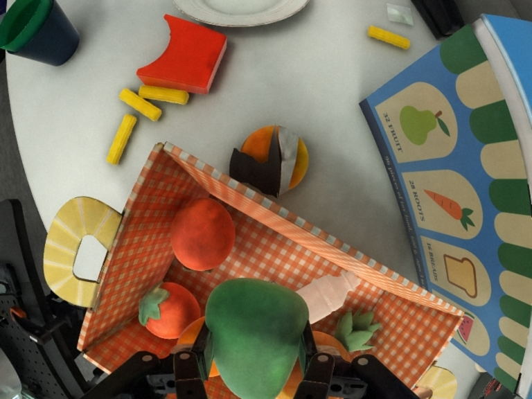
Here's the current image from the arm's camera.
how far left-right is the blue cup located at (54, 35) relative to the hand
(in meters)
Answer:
left: 0.224 m
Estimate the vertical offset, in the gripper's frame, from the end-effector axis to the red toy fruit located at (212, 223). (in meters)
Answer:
up: 0.066 m
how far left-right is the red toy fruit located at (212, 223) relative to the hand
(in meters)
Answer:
left: 0.032 m
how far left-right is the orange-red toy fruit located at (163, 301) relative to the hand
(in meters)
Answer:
left: 0.076 m
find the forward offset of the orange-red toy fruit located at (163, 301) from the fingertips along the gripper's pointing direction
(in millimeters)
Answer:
31 mm
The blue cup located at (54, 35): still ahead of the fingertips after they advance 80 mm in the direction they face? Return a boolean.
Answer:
false
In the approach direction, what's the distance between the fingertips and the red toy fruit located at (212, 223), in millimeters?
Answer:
30 mm
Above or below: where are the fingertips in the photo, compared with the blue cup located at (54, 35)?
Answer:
below
